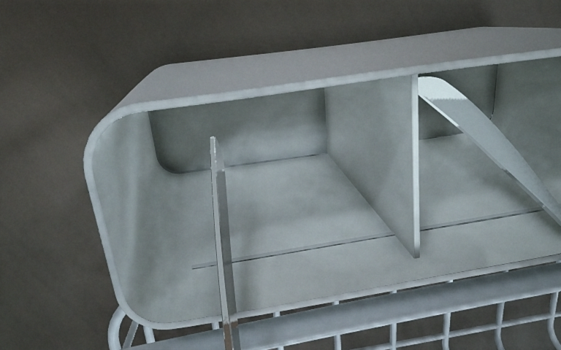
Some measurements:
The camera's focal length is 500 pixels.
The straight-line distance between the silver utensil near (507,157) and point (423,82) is 57 mm.
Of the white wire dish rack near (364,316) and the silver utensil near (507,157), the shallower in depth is the white wire dish rack.
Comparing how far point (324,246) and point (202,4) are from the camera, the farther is point (202,4).
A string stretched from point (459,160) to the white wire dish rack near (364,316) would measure 90 mm.
